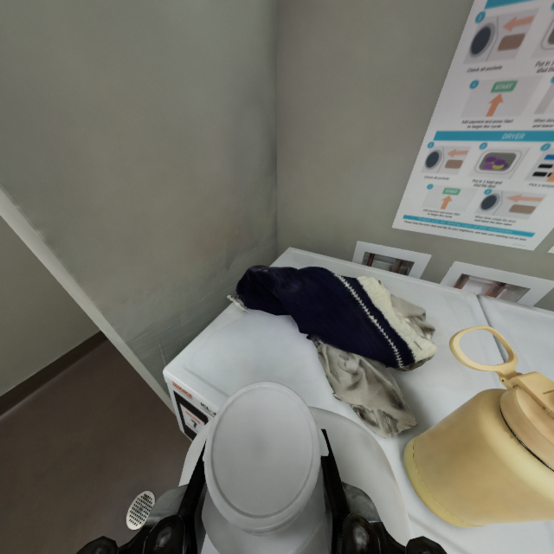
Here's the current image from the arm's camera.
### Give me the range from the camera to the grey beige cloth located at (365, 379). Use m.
0.373 m

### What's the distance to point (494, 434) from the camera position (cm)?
17.7 cm

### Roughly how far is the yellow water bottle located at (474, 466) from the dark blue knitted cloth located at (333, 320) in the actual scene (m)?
0.258 m

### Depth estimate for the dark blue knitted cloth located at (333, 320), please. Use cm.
42.3 cm

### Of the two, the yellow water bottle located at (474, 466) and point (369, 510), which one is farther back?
The yellow water bottle located at (474, 466)

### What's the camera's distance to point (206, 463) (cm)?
7.1 cm

